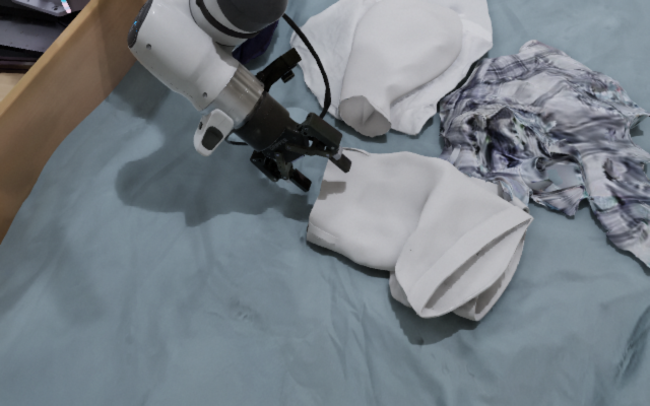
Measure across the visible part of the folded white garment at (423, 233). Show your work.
Actual size ≈ 31.0 cm
Opposite edges: (321, 185), (512, 275)
Apparent size = √((512 - 321)² + (275 - 185)²) = 211 px
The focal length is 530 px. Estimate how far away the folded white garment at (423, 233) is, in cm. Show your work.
Depth = focal length × actual size / apparent size = 530 × 31.0 / 211 = 77.9 cm
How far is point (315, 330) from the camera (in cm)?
72.2
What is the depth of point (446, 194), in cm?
76.7
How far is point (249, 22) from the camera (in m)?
0.657
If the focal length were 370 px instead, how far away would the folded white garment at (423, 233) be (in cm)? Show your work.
Depth = focal length × actual size / apparent size = 370 × 31.0 / 211 = 54.4 cm
